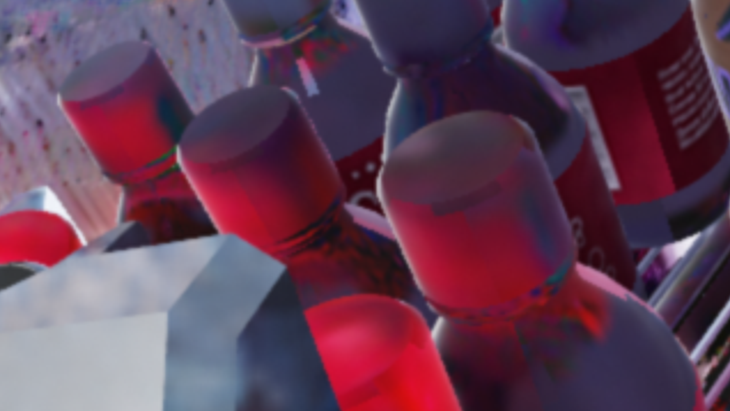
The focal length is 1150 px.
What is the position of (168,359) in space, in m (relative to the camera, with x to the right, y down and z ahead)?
(-0.021, 0.016, 0.123)

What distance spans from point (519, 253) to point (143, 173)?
118mm

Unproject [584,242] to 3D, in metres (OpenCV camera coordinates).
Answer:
(0.052, 0.009, 0.279)

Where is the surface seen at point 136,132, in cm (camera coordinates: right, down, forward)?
(-5.3, -1.7, 26.4)

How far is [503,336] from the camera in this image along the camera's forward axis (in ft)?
0.64

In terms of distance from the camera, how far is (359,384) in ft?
0.50

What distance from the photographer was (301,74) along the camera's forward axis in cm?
30.4

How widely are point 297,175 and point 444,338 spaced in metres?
0.04

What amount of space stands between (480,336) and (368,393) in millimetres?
48

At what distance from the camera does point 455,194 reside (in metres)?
0.18

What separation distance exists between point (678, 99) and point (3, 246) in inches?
7.02

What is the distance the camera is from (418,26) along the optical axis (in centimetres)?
25.0

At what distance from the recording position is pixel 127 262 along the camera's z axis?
0.14 meters

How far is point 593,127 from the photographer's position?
0.31m

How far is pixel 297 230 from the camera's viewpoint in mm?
224

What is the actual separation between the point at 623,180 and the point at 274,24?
10.4cm

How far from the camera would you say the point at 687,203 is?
1.063ft
